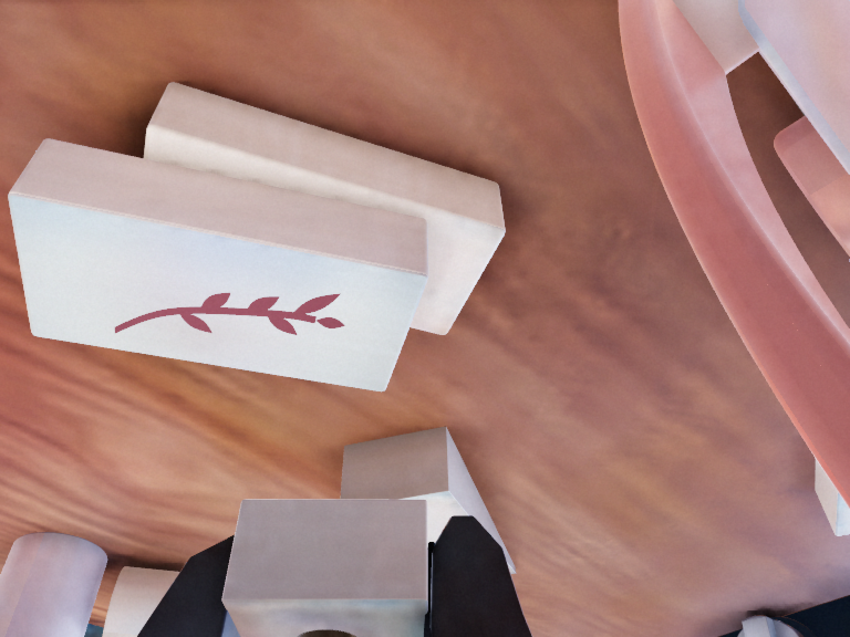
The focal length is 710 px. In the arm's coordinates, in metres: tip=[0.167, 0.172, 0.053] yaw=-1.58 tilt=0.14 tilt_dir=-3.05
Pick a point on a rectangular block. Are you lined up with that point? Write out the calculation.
Rectangular block: pixel (370, 176)
Where the gripper would land: (358, 313)
Gap right in the picture ~ 0.006 m
Gap up in the picture ~ 0.044 m
Picture right, in the arm's axes = (cos(yaw), sin(yaw)) = (cos(-1.58), sin(-1.58)) = (-0.009, -1.000)
Picture up, in the arm's axes = (-sin(yaw), cos(yaw)) = (1.000, -0.009)
Move = gap right * picture right + gap up * picture up = 0.006 * (-0.009, -1.000) + 0.044 * (1.000, -0.009) = (0.044, -0.006) m
Goal = tip + move = (0.167, 0.172) + (0.044, -0.006) = (0.211, 0.166) m
Length of the move = sqrt(0.044**2 + (-0.006)**2) = 0.044 m
Lined up (within 0.02 m)? 0.044 >= 0.02, so no
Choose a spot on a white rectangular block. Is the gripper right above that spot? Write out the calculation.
White rectangular block: pixel (257, 265)
Where the gripper would land: (358, 313)
Gap right in the picture ~ -0.011 m
Gap up in the picture ~ 0.041 m
Picture right, in the arm's axes = (cos(yaw), sin(yaw)) = (cos(-1.58), sin(-1.58)) = (-0.009, -1.000)
Picture up, in the arm's axes = (-sin(yaw), cos(yaw)) = (1.000, -0.009)
Move = gap right * picture right + gap up * picture up = -0.011 * (-0.009, -1.000) + 0.041 * (1.000, -0.009) = (0.041, 0.011) m
Goal = tip + move = (0.167, 0.172) + (0.041, 0.011) = (0.208, 0.183) m
Length of the move = sqrt(0.041**2 + 0.011**2) = 0.042 m
Lined up (within 0.02 m)? 0.042 >= 0.02, so no
